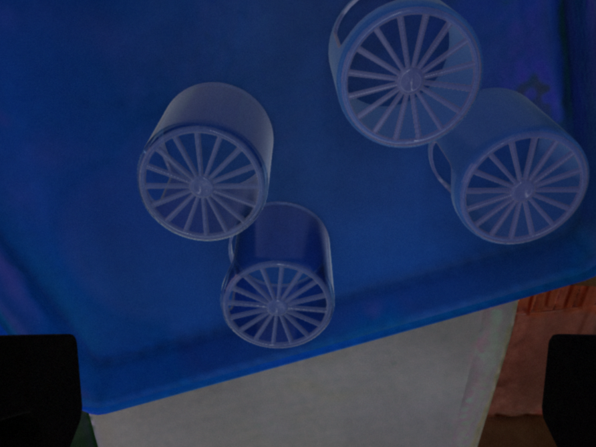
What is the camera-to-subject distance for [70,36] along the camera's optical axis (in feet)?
0.795

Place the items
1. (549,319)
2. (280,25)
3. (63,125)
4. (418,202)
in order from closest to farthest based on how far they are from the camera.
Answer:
1. (280,25)
2. (63,125)
3. (418,202)
4. (549,319)

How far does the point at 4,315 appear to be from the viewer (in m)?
0.288

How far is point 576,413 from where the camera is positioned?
0.078m

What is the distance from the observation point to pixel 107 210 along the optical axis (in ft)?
0.942

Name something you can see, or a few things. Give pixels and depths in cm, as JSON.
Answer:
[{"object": "clear housing", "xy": [271, 233], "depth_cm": 25.8}]

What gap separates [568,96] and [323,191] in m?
0.124

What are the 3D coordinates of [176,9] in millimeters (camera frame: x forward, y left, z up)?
(237, 54, 94)

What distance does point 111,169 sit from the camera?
27.5 centimetres

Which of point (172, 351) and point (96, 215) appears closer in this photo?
point (96, 215)

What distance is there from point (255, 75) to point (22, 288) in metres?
0.180

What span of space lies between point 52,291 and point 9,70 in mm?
129

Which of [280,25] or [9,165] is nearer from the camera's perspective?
[280,25]

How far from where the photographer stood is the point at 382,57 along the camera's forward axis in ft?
0.818

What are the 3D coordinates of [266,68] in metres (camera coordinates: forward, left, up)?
(0.251, 0.014, 0.072)

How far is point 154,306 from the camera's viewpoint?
1.051ft

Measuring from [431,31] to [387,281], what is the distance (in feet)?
0.451

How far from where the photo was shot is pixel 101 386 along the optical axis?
1.077ft
